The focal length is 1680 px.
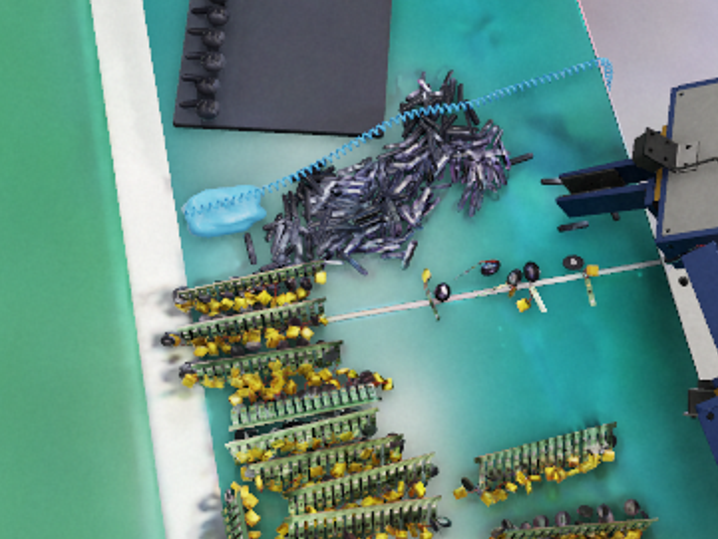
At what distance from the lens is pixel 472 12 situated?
155.7 centimetres

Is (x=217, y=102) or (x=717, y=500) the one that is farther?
(x=217, y=102)

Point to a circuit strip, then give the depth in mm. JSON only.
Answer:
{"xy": [311, 269], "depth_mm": 1394}

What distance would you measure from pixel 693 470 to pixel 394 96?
43.0cm

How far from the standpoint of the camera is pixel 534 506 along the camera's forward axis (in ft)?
4.342

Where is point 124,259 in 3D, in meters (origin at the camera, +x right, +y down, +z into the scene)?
(-0.196, -0.009, 1.430)

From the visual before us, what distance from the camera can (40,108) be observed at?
1.502m

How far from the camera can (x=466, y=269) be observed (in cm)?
142.4

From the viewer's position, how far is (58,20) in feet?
5.081

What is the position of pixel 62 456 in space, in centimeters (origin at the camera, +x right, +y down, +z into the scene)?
(-23.1, 14.6, 134.4)

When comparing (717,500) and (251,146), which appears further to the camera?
(251,146)

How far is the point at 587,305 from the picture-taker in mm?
1411

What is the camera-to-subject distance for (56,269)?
1.424 metres

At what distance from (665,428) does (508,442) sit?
5.11 inches

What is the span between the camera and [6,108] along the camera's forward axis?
1501 mm

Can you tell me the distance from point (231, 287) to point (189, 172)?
0.428 ft

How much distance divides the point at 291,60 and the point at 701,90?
1.242 ft
